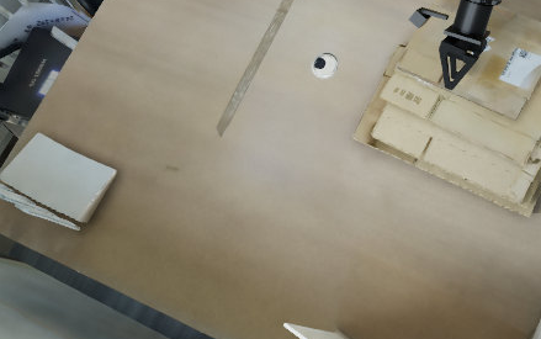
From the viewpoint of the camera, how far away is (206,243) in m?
1.31

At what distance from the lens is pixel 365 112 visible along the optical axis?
125.9 centimetres

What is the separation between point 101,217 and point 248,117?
372 mm

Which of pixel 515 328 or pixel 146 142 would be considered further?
pixel 146 142

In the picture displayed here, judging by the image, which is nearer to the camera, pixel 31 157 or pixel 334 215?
pixel 334 215

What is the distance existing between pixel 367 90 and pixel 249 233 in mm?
384

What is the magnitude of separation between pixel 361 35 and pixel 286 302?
0.59 meters

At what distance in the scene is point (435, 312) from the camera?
45.27 inches

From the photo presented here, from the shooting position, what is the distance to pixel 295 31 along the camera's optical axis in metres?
1.40

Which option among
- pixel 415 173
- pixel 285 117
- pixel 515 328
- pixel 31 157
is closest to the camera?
pixel 515 328

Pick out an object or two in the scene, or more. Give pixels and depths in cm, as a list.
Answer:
- white router [77, 180]: 139.6 cm
- flat carton [494, 134]: 112.3 cm

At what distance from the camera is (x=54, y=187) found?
1.40 meters

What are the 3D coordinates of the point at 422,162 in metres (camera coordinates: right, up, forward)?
(0.293, 0.013, 1.197)

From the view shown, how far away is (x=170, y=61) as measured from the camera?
1462mm

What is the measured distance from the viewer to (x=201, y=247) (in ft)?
4.30

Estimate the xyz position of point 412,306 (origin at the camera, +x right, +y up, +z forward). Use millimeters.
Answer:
(263, -253, 1164)

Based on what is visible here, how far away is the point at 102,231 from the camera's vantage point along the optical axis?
137.9 centimetres

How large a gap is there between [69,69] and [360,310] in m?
0.88
